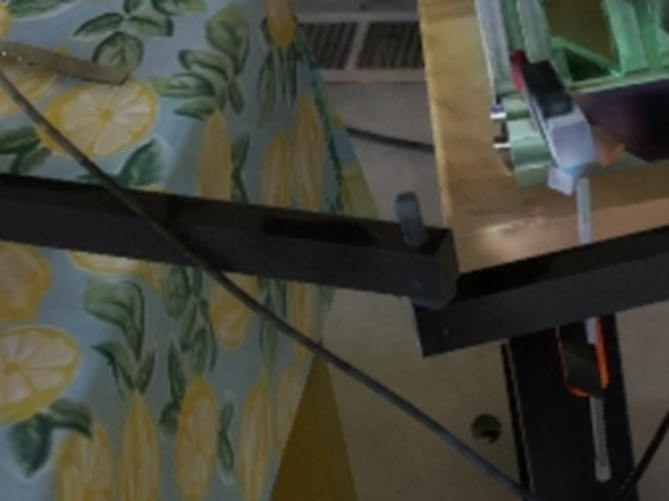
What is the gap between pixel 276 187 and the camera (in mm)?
1619

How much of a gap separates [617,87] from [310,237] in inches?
15.32

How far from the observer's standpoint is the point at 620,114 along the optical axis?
4.374 feet

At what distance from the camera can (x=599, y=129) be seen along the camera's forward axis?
1.337 metres

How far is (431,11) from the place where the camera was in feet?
4.947

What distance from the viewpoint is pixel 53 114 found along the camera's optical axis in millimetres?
1501

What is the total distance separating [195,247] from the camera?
100.9cm

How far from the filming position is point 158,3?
1572 mm

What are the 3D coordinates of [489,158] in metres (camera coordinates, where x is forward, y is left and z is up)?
(1.391, -0.088, 0.052)

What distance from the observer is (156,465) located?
1.402m

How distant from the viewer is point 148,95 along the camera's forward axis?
4.920 ft

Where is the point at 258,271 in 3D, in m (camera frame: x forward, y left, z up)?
(1.004, 0.031, -0.009)

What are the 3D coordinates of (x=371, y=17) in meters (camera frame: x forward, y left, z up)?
(2.815, -0.042, 0.268)
